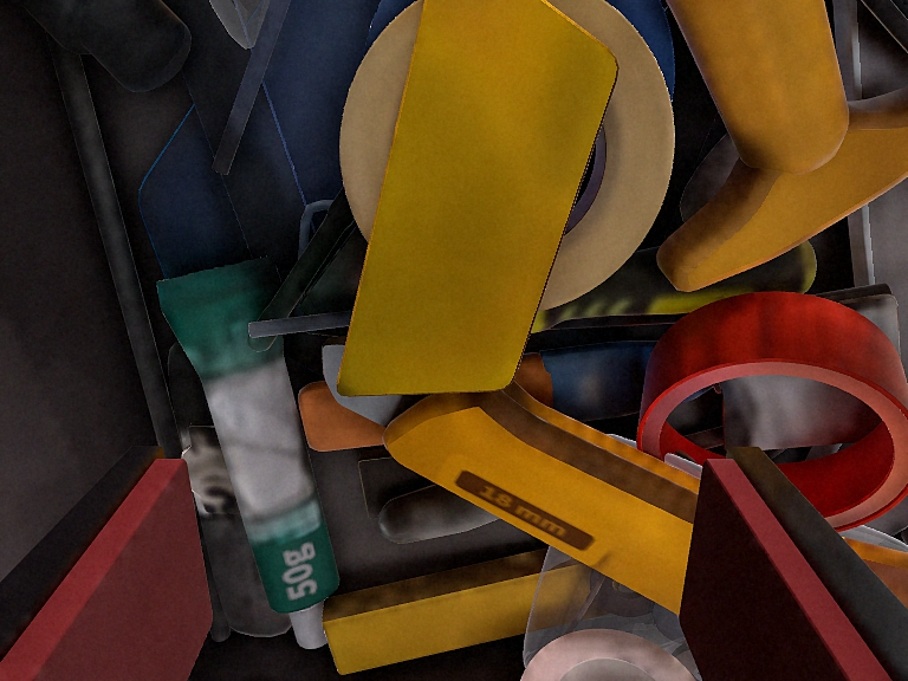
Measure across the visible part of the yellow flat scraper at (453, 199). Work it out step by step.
Physical size ≈ 4.2 cm
Endpoints: (381, 183), (567, 226)
Size in pixels = sqrt((567 - 381)^2 + (226 - 183)^2) = 191 px
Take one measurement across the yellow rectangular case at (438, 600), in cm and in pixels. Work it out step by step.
Physical size ≈ 2.7 cm
Endpoints: (432, 573), (449, 650)
Size in pixels = sqrt((449 - 432)^2 + (650 - 573)^2) = 79 px
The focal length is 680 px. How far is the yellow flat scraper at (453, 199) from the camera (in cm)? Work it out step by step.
Distance = focal length * physical size / size in pixels = 680 * 4.2 / 191 = 15.0 cm
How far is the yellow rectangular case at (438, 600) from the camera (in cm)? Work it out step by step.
Distance = focal length * physical size / size in pixels = 680 * 2.7 / 79 = 23.2 cm
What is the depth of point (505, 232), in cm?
15.1
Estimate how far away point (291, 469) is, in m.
0.22
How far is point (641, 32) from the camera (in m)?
0.15
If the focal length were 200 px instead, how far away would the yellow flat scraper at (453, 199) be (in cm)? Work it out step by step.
Distance = focal length * physical size / size in pixels = 200 * 4.2 / 191 = 4.4 cm
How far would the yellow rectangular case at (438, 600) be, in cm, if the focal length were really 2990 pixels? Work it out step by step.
Distance = focal length * physical size / size in pixels = 2990 * 2.7 / 79 = 102.2 cm
